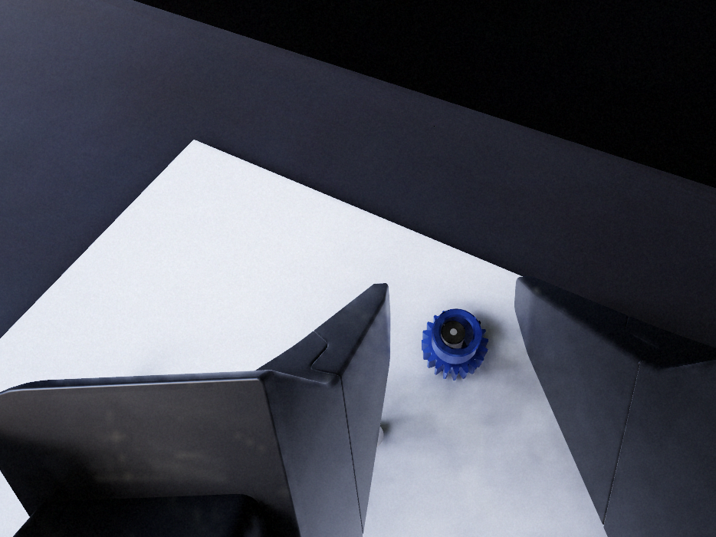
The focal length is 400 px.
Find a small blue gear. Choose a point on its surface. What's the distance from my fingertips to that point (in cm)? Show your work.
Where the fingertips would meet: at (452, 298), depth ≈ 11.2 cm
Small blue gear: at (470, 358), depth ≈ 13.0 cm
Ahead = object depth - fingertip depth = 13.0 - 11.2 = 1.8 cm
Right of the fingertips ≈ 0.8 cm
Down from the fingertips ≈ 2.1 cm
Total distance = sqrt(ahead^2 + right^2 + down^2) = sqrt(1.8^2 + 0.8^2 + 2.1^2) = 2.9 cm
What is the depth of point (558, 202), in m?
0.18
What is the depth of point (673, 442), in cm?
5.4
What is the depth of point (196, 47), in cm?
23.5
